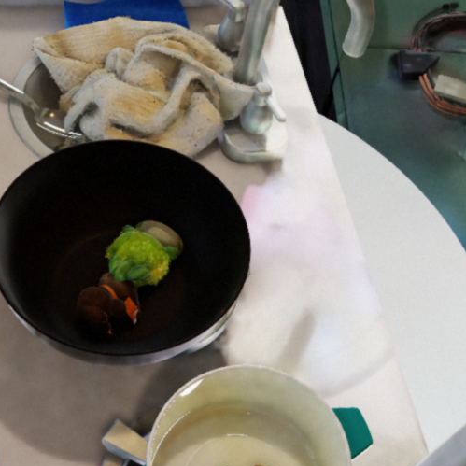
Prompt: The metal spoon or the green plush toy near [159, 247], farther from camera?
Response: The metal spoon

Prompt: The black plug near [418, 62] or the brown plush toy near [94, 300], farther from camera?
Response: The black plug

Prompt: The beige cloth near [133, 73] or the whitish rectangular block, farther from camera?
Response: The whitish rectangular block

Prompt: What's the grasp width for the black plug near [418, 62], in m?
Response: 0.094 metres

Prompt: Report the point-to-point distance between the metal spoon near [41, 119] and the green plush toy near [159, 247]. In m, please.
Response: 0.197 metres

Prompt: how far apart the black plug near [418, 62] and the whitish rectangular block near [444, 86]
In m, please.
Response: 0.094 metres

